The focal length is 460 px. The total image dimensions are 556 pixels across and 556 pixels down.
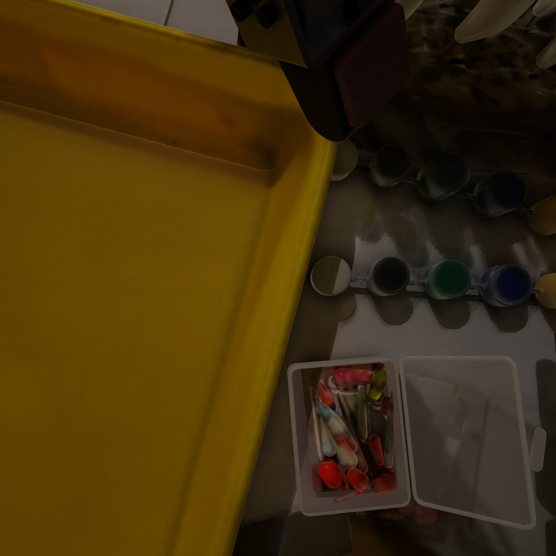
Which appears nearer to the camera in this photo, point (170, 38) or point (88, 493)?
point (170, 38)

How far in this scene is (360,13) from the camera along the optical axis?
9.8 cm

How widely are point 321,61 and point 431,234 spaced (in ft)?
0.53

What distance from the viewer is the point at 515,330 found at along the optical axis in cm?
23.6

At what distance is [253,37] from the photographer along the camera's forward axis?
3.90 inches

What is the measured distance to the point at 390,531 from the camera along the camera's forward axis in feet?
0.72

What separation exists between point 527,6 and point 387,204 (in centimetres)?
10.4

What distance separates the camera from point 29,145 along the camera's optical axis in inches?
9.17

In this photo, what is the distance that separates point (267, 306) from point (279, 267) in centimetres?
1.7

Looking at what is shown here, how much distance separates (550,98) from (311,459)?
0.648ft

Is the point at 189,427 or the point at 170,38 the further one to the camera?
the point at 189,427

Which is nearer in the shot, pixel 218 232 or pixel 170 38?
pixel 170 38

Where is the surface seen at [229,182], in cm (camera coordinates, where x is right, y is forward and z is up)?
(-2.5, 23.5, 4.9)

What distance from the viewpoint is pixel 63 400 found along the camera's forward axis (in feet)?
0.73

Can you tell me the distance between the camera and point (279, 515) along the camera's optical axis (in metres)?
0.22

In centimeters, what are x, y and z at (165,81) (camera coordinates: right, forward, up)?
(-5.3, 21.4, 9.3)

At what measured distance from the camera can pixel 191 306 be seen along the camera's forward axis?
0.748 ft
